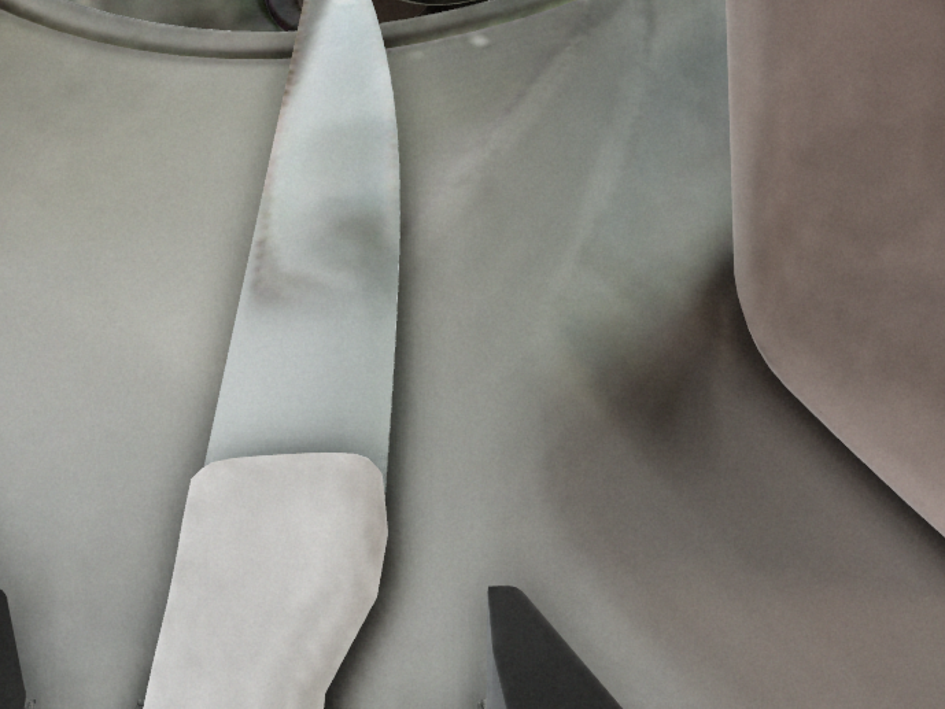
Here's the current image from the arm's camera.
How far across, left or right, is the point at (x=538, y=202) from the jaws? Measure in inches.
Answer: Right: 1.3 inches.
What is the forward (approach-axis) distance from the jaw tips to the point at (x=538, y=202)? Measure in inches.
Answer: 2.6 inches.
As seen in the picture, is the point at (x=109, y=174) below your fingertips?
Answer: No.
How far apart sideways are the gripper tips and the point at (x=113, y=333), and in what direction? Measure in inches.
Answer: Left: 1.3 inches.
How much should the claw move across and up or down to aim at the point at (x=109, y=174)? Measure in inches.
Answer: Left: 1.6 inches and up: 1.5 inches.
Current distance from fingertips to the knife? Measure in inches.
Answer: 0.3 inches.
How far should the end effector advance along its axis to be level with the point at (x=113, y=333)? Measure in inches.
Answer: 1.9 inches.
